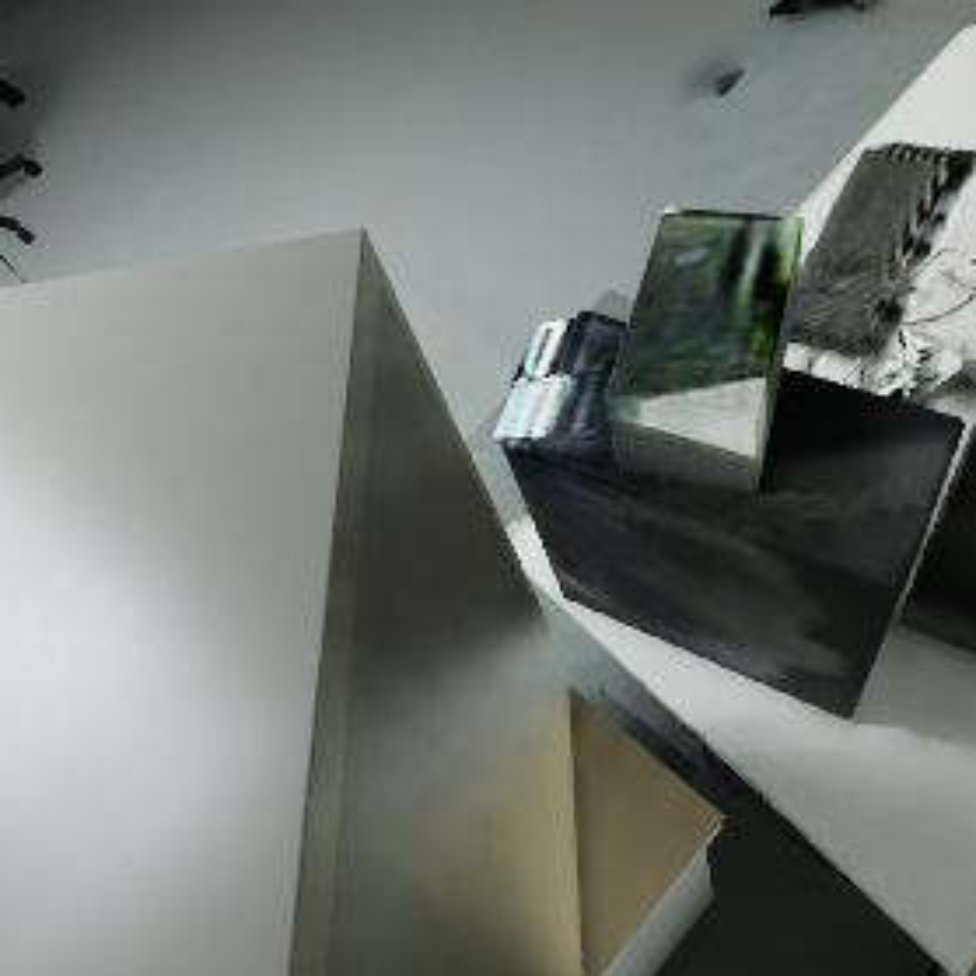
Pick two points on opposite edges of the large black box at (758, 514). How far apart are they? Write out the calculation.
Physical size ~ 40.7 cm
Edge pixels: (500, 419), (912, 572)
Apparent size = sqrt((912 - 500)**2 + (572 - 419)**2) = 439 px
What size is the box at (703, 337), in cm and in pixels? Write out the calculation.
Physical size ~ 24.7 cm
Edge pixels: (674, 475), (730, 213)
Apparent size = sqrt((730 - 674)**2 + (475 - 213)**2) = 268 px
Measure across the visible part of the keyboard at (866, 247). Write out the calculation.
Physical size ~ 14.4 cm
Edge pixels: (826, 227), (905, 266)
Apparent size = sqrt((905 - 826)**2 + (266 - 227)**2) = 88 px
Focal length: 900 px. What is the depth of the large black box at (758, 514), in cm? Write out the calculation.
Depth = focal length * physical size / apparent size = 900 * 40.7 / 439 = 83.4 cm
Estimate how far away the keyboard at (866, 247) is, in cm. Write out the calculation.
Depth = focal length * physical size / apparent size = 900 * 14.4 / 88 = 147.3 cm
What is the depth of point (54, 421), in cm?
43.0
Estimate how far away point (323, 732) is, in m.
0.33
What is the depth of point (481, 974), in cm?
50.9
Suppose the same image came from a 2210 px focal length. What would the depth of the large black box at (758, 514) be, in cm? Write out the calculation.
Depth = focal length * physical size / apparent size = 2210 * 40.7 / 439 = 204.9 cm
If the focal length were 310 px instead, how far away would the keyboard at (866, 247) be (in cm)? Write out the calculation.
Depth = focal length * physical size / apparent size = 310 * 14.4 / 88 = 50.7 cm
